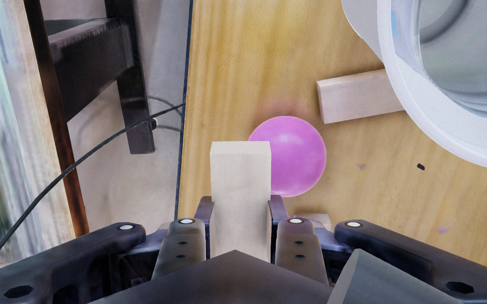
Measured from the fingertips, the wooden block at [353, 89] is 11.7 centimeters away.
